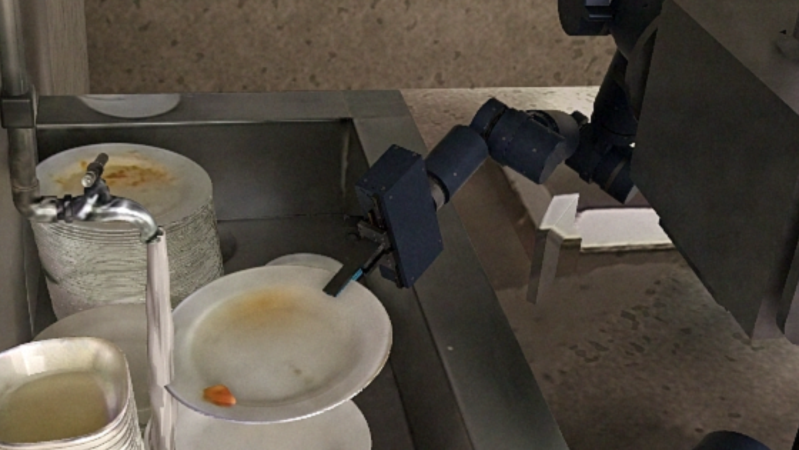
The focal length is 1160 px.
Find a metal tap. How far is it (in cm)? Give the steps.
Location: (100, 205)
Edges: (64, 194), (153, 218)
Size in pixels = sqrt((153 - 64)^2 + (218 - 194)^2) = 92 px
Real size ≈ 8.3 cm
Depth = focal length * real size / size in pixels = 1160 * 8.3 / 92 = 104.7 cm
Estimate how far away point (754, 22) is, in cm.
107.2
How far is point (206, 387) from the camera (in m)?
1.182
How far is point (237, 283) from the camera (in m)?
1.305
